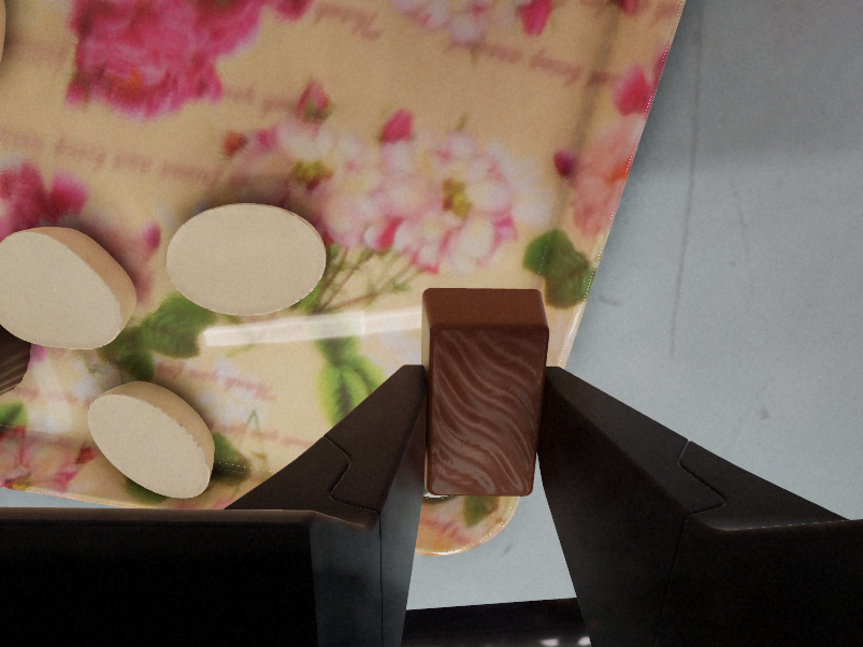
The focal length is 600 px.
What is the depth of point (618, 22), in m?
0.135
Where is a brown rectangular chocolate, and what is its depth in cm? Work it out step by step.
Location: (469, 415)
Opposite edges: (485, 288), (485, 496)
Size in pixels = 496 − 288 = 208 px
True size ≈ 3.7 cm
Depth = focal length × true size / size in pixels = 600 × 3.7 / 208 = 10.7 cm
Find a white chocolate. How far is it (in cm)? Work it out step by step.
Location: (132, 423)
Opposite edges: (102, 394), (208, 482)
Size in pixels = √((208 − 102)² + (482 − 394)²) = 138 px
True size ≈ 3.9 cm
Depth = focal length × true size / size in pixels = 600 × 3.9 / 138 = 17.0 cm
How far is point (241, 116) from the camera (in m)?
0.147
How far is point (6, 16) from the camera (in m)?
0.139
